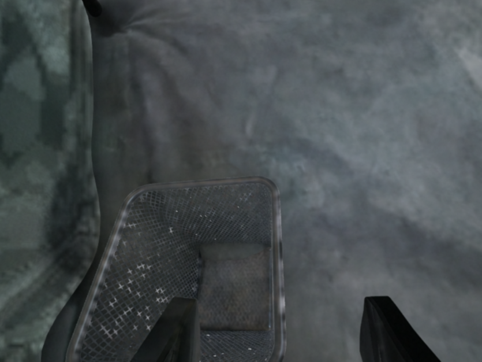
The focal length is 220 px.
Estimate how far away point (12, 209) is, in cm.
12.8
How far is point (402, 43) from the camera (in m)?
0.233
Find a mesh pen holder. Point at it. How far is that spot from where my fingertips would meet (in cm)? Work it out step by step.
Where the fingertips would meet: pixel (281, 320), depth ≈ 6.7 cm
Mesh pen holder: pixel (255, 299), depth ≈ 18.9 cm
Ahead = object depth - fingertip depth = 18.9 - 6.7 = 12.2 cm
Right of the fingertips ≈ -1.5 cm
Down from the fingertips ≈ 6.2 cm
Distance = √(ahead² + right² + down²) = √(12.2² + (-1.5)² + 6.2²) = 13.8 cm
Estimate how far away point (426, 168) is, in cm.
20.4
